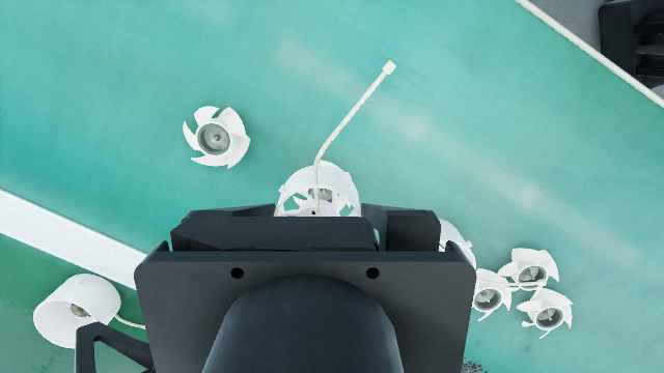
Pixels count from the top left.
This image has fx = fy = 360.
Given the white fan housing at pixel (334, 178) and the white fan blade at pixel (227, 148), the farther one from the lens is the white fan blade.
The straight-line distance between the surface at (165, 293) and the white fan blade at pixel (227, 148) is 15.1 centimetres.
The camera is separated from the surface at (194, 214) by 13.0 centimetres.
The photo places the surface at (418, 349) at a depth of 11.6 centimetres.
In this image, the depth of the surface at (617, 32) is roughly 62.6 centimetres.
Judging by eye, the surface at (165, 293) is 10.8 centimetres from the camera.
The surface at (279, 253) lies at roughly 10.8 centimetres from the camera.
